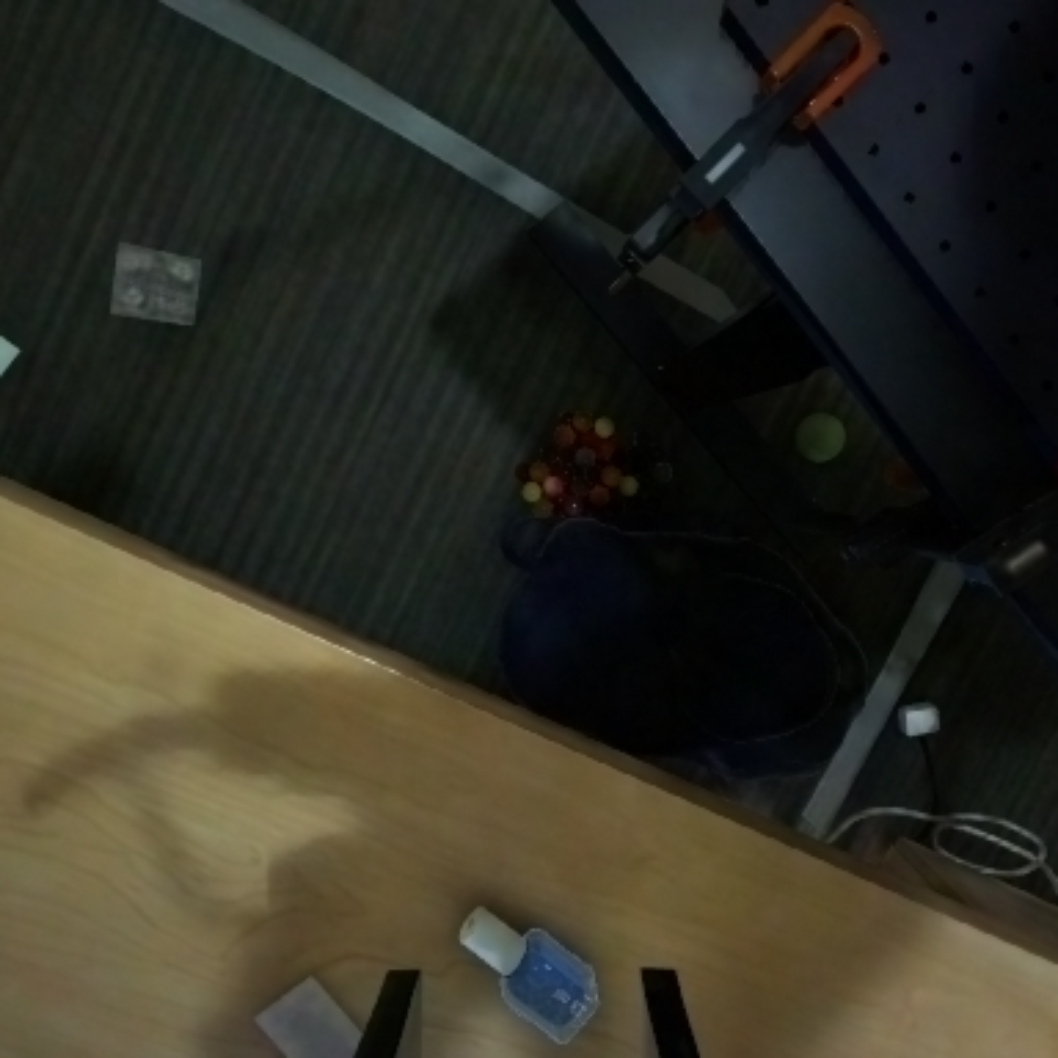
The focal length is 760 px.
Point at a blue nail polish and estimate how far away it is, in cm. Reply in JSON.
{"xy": [541, 976], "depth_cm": 34.8}
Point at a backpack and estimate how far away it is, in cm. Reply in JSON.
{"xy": [756, 643], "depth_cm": 95.1}
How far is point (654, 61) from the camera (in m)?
0.32
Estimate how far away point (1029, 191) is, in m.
0.32
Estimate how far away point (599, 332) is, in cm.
107.8
